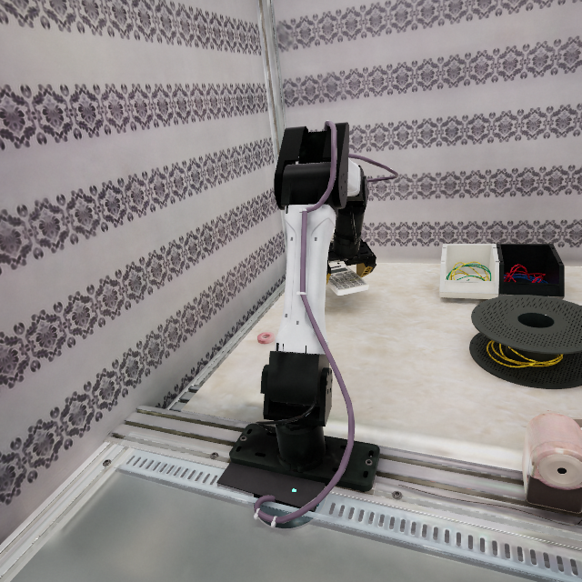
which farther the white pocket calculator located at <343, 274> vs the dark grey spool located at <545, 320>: the white pocket calculator
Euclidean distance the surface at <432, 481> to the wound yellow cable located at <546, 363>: 0.31 m
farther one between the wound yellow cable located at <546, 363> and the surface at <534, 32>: the surface at <534, 32>
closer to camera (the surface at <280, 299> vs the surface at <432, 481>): the surface at <432, 481>
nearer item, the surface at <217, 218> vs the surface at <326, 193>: the surface at <326, 193>
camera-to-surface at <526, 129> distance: 1.01 m
